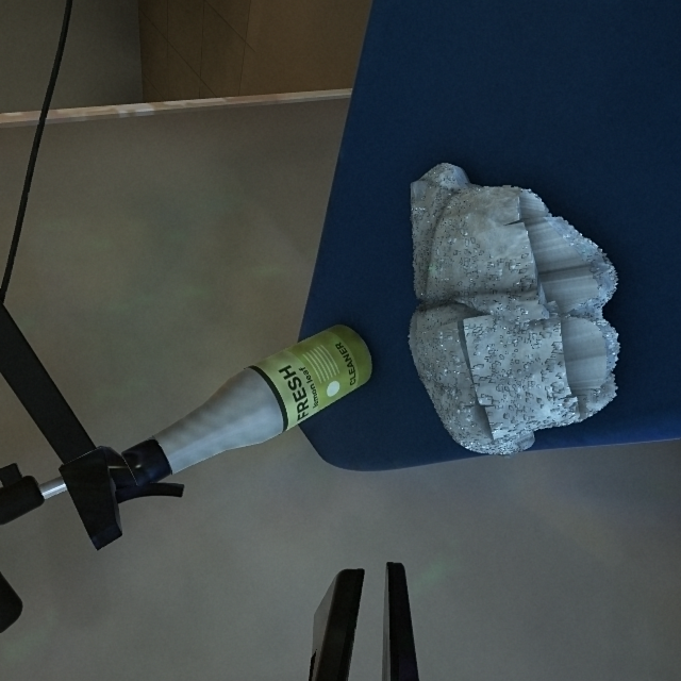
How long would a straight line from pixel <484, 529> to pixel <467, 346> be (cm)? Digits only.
47.0
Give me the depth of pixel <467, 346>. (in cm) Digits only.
22.5
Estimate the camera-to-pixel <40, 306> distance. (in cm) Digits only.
57.3
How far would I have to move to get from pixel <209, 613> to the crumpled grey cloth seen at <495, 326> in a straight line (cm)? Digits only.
43.0
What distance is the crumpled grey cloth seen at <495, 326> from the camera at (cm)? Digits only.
21.4
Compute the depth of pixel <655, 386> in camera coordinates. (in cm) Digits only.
22.8
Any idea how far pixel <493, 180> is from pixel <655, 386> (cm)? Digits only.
14.4
